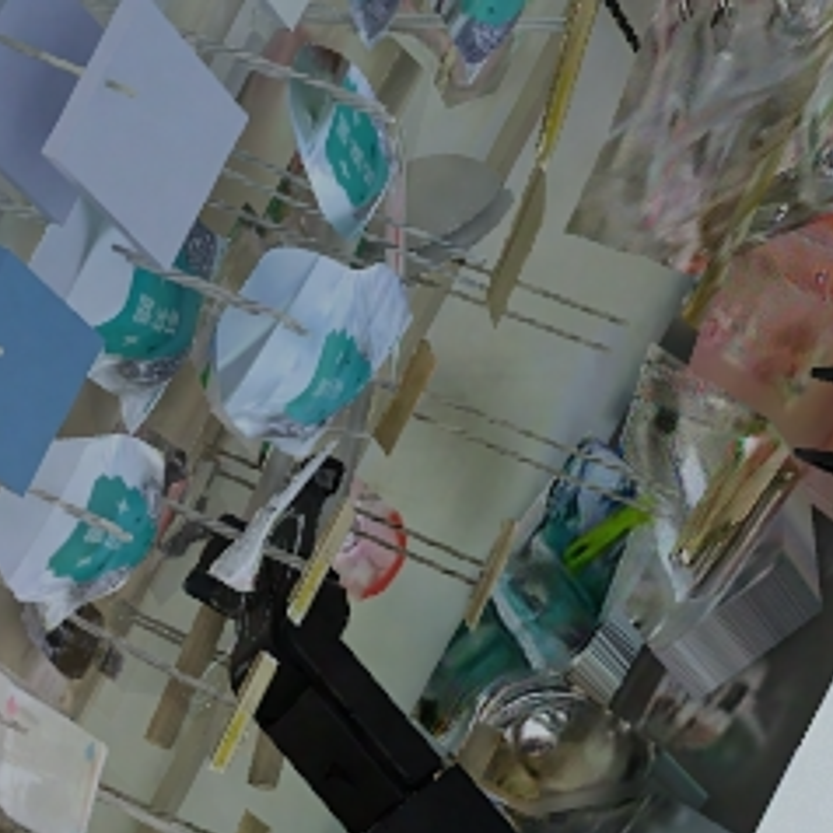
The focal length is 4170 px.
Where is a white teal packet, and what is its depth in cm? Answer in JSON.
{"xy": [348, 341], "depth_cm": 271.3}
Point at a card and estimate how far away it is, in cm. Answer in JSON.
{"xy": [36, 792], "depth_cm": 279.7}
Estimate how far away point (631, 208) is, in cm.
322.3
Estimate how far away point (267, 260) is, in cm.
268.6
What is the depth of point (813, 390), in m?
3.95
